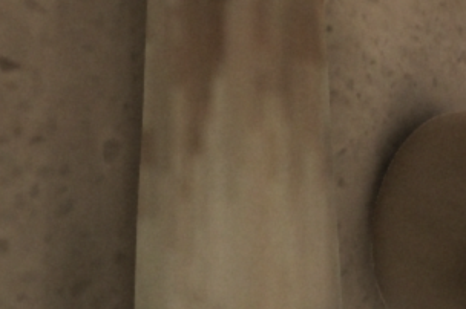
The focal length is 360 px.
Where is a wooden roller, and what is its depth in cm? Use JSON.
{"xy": [209, 273], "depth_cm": 5.0}
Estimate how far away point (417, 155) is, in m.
0.10
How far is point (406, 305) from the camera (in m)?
0.10
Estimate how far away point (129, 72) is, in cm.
7.9
